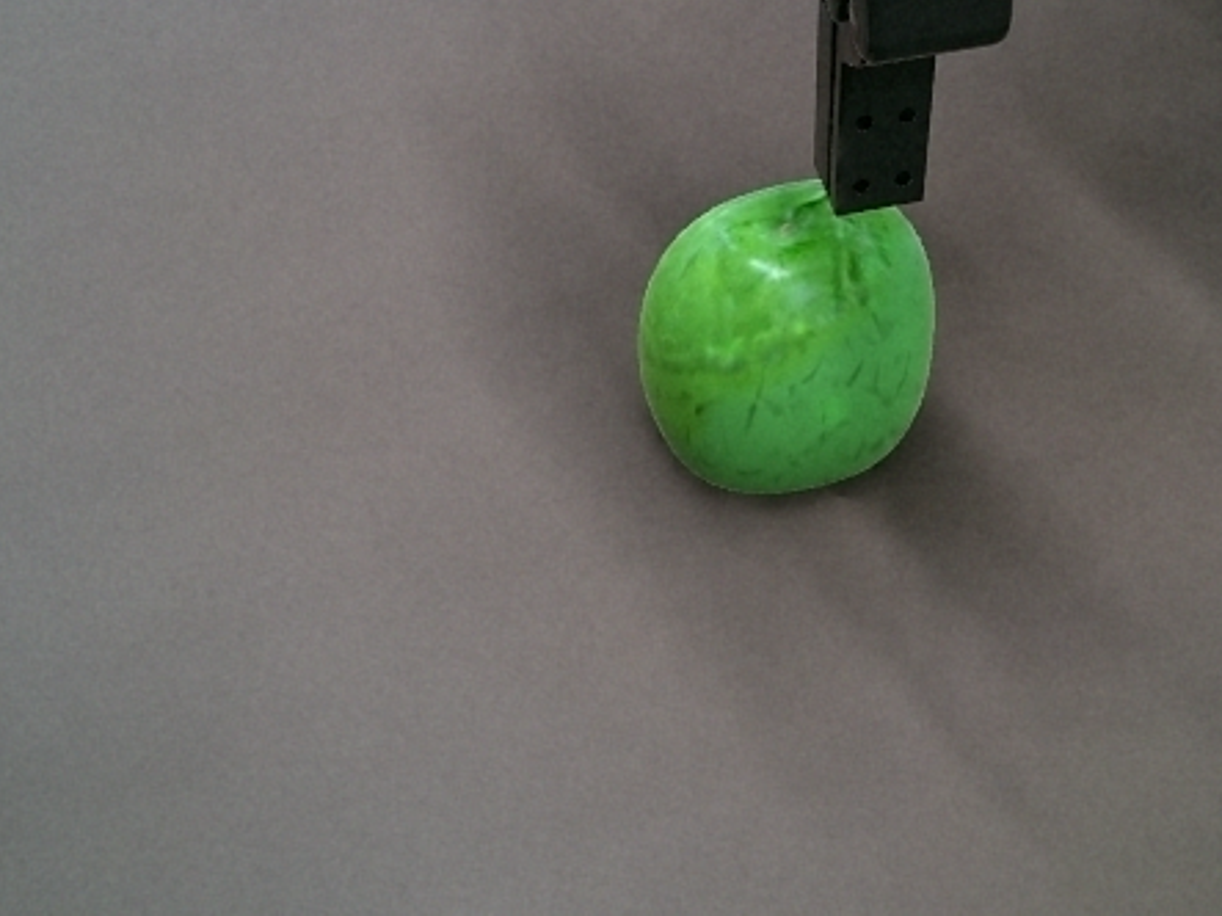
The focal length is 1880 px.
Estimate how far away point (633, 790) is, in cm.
43.7
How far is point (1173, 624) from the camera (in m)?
0.47
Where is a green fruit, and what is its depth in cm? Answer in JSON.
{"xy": [757, 368], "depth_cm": 45.7}
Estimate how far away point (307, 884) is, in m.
0.42
